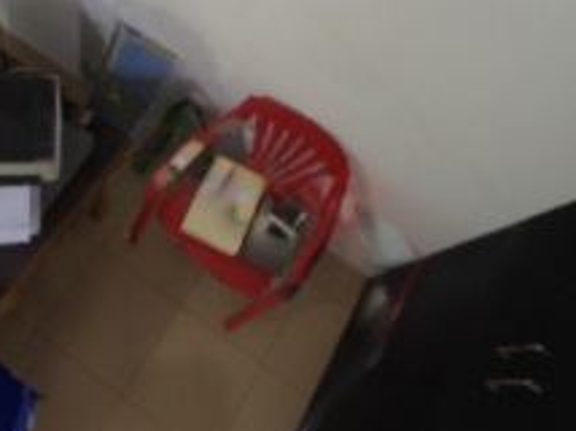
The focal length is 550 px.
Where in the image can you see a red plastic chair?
[230, 214]

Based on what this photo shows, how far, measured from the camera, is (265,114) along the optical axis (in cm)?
183.3

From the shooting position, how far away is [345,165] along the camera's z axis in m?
1.832

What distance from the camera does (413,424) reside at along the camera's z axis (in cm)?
164.3

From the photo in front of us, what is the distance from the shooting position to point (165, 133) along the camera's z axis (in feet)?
7.139

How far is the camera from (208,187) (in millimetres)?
1940

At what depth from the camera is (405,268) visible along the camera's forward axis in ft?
7.570

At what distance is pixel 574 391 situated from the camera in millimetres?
1226
